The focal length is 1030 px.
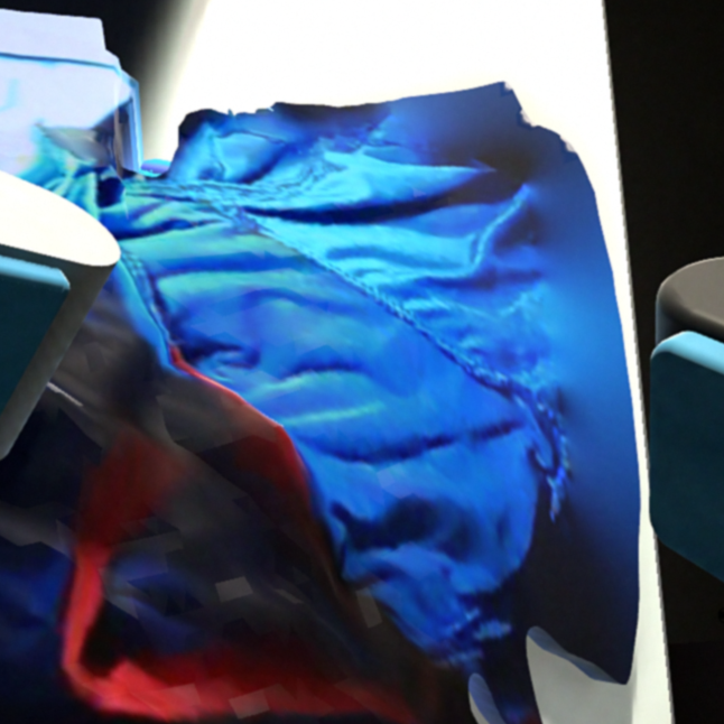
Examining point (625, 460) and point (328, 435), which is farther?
point (625, 460)

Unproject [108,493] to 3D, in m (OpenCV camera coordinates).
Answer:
(-0.047, 0.024, 0.192)

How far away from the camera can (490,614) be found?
22.3 cm

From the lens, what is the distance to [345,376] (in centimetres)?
21.7

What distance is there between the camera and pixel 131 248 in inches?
8.35

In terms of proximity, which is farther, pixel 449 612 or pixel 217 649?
pixel 449 612

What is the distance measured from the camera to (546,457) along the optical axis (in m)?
0.236

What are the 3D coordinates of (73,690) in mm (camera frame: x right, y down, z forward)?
(-54, 61, 192)

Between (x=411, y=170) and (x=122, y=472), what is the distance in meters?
0.100

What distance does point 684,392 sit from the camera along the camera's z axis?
3.34 inches

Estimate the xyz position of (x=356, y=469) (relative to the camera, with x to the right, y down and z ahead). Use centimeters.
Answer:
(-0.1, 2.2, 21.6)

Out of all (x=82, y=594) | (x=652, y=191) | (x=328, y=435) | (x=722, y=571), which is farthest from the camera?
(x=652, y=191)

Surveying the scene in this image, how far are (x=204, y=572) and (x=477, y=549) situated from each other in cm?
6.2

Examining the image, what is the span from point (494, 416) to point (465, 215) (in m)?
0.048

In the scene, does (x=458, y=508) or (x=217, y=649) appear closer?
(x=217, y=649)

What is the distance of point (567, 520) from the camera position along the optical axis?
0.766 ft

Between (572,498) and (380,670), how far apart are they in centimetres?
6.0

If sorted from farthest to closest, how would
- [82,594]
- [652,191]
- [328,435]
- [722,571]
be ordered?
[652,191], [328,435], [82,594], [722,571]

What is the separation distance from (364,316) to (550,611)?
7.8cm

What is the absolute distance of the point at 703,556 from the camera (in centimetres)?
9.0

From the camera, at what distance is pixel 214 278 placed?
0.216 m

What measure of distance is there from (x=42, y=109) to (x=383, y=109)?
8.3 centimetres

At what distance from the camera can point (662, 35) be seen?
28.27 inches
